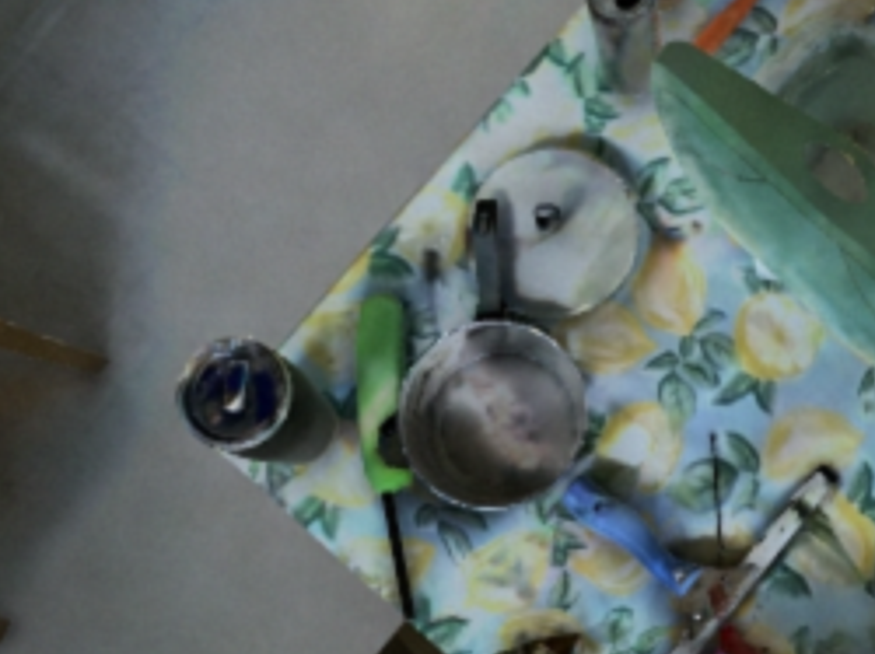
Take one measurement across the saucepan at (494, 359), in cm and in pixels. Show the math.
True span ≈ 13.3 cm
Edges: (441, 338), (587, 397)
Apparent span = √((587 − 441)² + (397 − 338)²) = 157 px
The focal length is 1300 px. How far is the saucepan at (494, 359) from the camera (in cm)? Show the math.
Depth = focal length × true span ÷ apparent span = 1300 × 13.3 ÷ 157 = 110.1 cm
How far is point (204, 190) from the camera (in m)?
2.034
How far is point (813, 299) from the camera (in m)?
0.787
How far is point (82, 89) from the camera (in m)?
2.088
